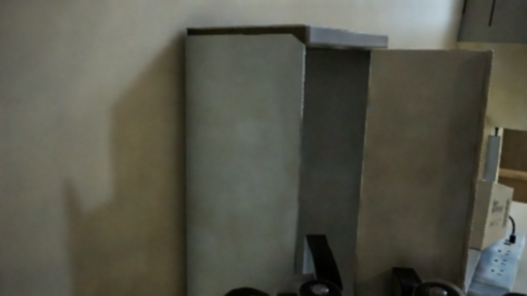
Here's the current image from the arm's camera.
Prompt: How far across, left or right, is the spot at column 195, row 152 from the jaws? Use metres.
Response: Left 0.057 metres

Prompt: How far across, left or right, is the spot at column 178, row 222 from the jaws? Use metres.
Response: Left 0.065 metres

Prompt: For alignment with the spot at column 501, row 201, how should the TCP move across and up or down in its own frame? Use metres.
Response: Right 0.178 metres and down 0.058 metres

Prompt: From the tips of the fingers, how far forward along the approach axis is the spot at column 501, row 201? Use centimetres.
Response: Approx. 22.9 centimetres

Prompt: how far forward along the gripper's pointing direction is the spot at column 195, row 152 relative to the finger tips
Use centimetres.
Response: Approx. 1.1 centimetres

